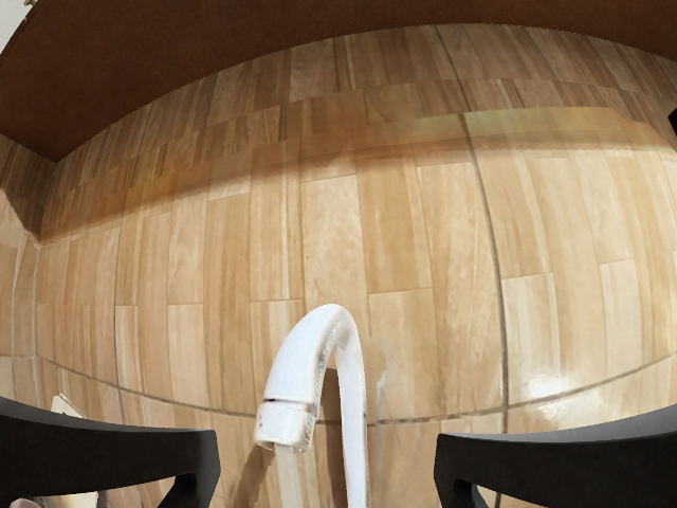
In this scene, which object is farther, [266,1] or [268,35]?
[268,35]

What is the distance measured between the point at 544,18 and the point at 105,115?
2.603ft

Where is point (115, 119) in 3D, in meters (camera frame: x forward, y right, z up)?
(0.436, -0.449, 0.272)

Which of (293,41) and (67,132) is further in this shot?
(67,132)

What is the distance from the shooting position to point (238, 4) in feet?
0.91

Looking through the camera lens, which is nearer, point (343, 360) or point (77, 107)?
point (343, 360)

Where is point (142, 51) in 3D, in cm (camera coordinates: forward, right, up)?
(30.8, -30.0, 30.9)

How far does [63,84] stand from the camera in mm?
299

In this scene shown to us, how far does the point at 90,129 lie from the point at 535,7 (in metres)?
0.84

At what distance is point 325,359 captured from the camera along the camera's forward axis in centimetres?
12.0

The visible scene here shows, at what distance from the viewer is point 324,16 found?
0.32 meters

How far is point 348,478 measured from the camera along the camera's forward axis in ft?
0.68

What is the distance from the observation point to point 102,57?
28.8 centimetres

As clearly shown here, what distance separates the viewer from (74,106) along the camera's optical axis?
1.181 feet

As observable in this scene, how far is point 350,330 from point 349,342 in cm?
1.5

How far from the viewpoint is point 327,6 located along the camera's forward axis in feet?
0.98

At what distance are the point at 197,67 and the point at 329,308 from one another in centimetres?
44.9
